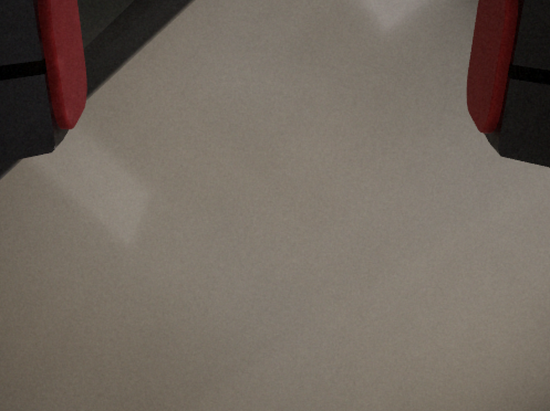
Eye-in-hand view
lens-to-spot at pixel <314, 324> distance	56 inches
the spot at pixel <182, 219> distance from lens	51 inches
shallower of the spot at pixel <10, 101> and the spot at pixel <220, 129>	the spot at pixel <10, 101>
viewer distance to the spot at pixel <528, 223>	51 inches
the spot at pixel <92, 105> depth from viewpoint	46 inches
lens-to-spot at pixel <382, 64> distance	45 inches
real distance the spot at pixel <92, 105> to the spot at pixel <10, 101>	43 inches
